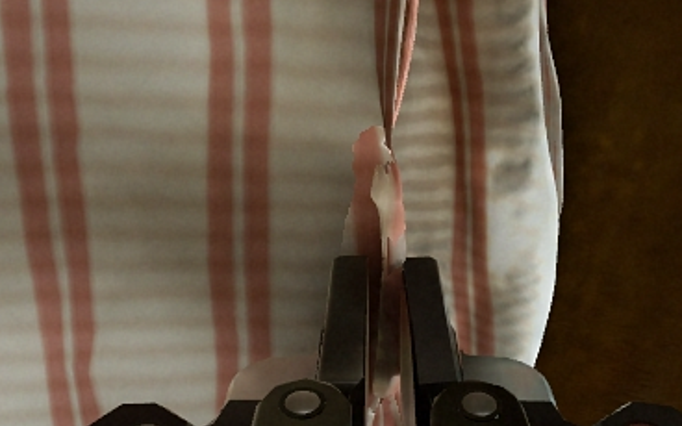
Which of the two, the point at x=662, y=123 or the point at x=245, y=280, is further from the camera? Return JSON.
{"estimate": "point at x=662, y=123"}

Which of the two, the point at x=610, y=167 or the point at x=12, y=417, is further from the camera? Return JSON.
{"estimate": "point at x=610, y=167"}

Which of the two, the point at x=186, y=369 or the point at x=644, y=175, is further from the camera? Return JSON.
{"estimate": "point at x=644, y=175"}

